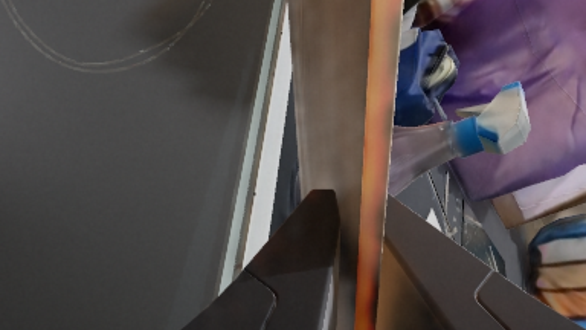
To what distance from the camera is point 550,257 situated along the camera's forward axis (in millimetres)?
1295

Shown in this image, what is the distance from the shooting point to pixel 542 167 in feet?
3.385

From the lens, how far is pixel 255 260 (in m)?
0.080

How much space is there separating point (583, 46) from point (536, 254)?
1.890 feet

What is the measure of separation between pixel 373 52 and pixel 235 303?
30 millimetres

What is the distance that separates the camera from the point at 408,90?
78.4cm

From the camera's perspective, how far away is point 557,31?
2.870 ft

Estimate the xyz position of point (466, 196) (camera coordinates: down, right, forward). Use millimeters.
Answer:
(54, 303, 1129)

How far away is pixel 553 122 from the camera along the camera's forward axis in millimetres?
967

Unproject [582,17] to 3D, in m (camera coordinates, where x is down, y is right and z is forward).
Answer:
(-0.200, 0.392, 0.865)

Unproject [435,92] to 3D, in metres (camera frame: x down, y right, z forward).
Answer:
(-0.091, 0.178, 0.801)

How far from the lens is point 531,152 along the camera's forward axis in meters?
1.006

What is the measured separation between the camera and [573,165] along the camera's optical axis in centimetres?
102.1

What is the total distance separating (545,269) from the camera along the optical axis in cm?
128.4

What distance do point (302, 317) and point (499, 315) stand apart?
20 mm

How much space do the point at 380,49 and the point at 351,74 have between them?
0.017m

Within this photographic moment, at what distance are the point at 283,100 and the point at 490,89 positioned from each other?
1.628ft

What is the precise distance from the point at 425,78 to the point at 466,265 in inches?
29.18
